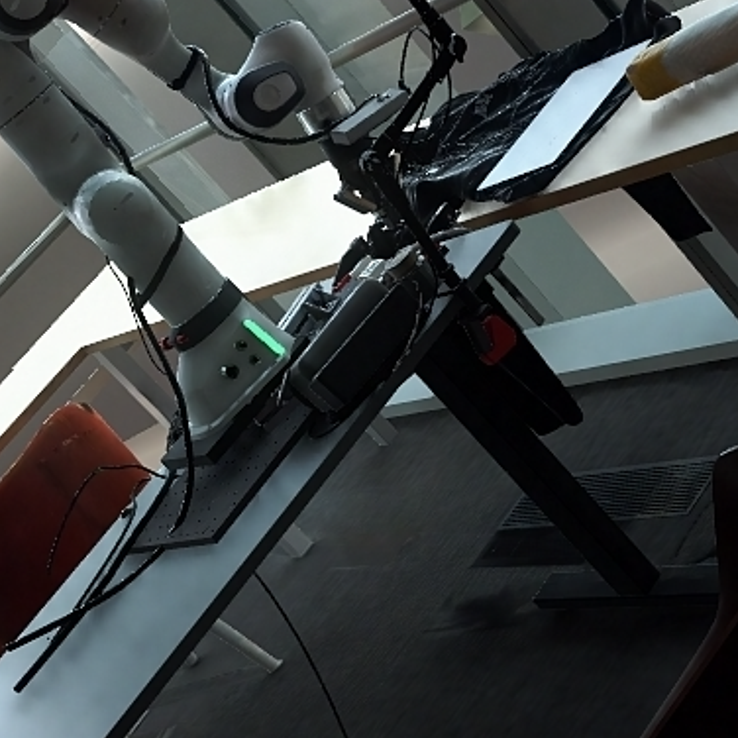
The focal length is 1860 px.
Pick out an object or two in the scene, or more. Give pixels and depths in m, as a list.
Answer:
- dark grey rounded box (350,342): 2.600 m
- white flat board (591,101): 2.877 m

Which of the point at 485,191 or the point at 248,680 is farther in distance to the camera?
the point at 248,680

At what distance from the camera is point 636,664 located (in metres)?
3.08

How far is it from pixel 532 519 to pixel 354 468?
3.366 feet

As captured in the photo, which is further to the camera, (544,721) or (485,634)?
(485,634)

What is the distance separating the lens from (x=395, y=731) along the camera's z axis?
11.467ft

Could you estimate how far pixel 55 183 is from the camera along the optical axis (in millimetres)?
2736

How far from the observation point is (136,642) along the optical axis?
8.250 ft

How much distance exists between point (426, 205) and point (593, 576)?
29.77 inches

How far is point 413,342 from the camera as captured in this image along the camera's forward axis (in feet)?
8.71

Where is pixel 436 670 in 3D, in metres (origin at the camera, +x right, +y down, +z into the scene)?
(0.130, 0.578, 3.567)

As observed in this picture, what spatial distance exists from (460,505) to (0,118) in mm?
1731

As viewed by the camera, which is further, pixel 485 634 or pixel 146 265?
pixel 485 634

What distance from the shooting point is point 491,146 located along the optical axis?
10.122 ft

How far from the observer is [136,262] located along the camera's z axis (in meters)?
2.71

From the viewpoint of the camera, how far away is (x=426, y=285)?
2742 mm

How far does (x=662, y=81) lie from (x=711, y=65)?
0.274ft

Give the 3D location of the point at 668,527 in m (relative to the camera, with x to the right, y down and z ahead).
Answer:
(0.539, 0.285, 3.364)
